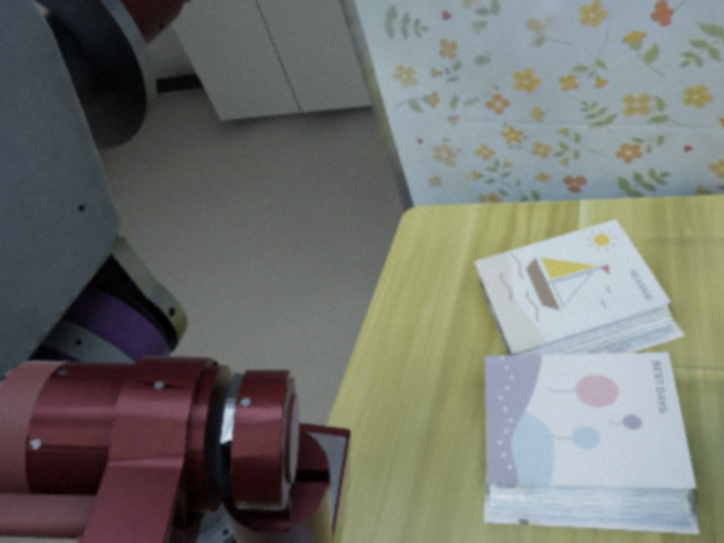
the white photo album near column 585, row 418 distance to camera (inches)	21.5
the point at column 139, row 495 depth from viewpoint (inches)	7.4
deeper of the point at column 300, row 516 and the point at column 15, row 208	point at column 15, row 208
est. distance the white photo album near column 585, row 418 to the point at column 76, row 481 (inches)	18.3
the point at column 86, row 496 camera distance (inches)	8.0
